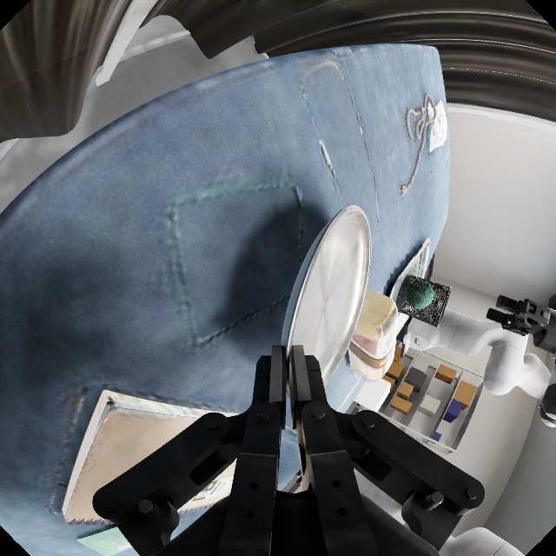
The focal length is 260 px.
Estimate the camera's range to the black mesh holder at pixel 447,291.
0.409 metres
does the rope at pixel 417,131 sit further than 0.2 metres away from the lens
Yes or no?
yes
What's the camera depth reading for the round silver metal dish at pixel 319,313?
0.173 metres
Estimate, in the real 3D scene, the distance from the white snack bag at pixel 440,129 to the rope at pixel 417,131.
0.161 metres
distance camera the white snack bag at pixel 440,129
0.402 metres
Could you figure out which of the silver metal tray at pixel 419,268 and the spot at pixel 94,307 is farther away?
the silver metal tray at pixel 419,268
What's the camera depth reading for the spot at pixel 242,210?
0.153 metres
